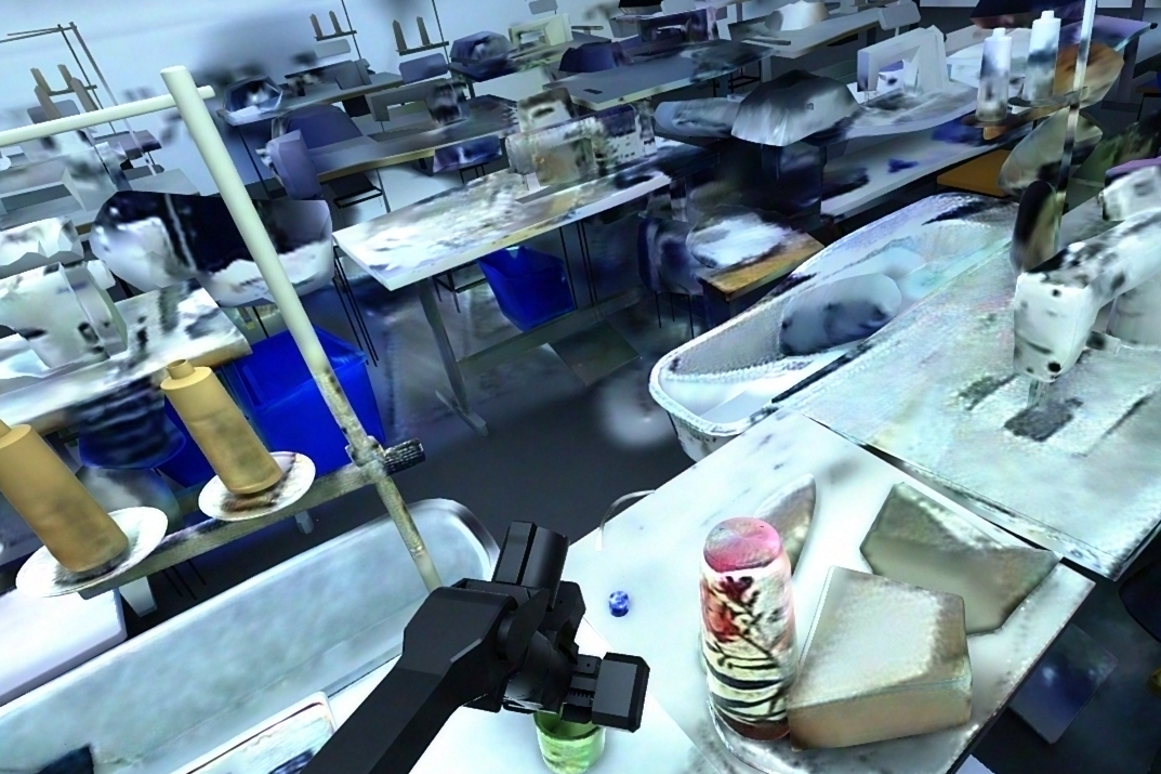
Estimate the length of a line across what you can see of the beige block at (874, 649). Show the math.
Actual span ≈ 17.1 cm
Edges: (867, 572), (883, 740)
Span in the image = sqrt((883 - 867)^2 + (740 - 572)^2) = 169 px
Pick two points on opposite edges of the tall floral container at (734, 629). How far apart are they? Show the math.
Actual span ≈ 9.0 cm
Edges: (700, 633), (796, 624)
Span in the image = sqrt((796 - 700)^2 + (633 - 624)^2) = 96 px
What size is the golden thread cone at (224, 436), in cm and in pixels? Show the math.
Actual span ≈ 13.1 cm
Edges: (172, 362), (261, 490)
Span in the image = sqrt((261 - 172)^2 + (490 - 362)^2) = 156 px
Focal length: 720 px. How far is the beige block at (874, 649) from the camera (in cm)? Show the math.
Distance = focal length * actual span / span in the image = 720 * 17.1 / 169 = 72.9 cm
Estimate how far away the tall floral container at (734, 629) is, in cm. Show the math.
Distance = focal length * actual span / span in the image = 720 * 9.0 / 96 = 67.5 cm
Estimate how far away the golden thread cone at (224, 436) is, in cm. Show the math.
Distance = focal length * actual span / span in the image = 720 * 13.1 / 156 = 60.5 cm
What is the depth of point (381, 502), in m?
2.250
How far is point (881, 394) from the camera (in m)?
1.184
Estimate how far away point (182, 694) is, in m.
1.023
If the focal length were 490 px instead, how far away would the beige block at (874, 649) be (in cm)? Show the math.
Distance = focal length * actual span / span in the image = 490 * 17.1 / 169 = 49.6 cm
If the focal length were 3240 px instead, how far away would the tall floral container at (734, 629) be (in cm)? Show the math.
Distance = focal length * actual span / span in the image = 3240 * 9.0 / 96 = 303.8 cm
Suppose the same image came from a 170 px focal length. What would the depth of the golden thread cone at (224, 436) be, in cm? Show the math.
Distance = focal length * actual span / span in the image = 170 * 13.1 / 156 = 14.3 cm
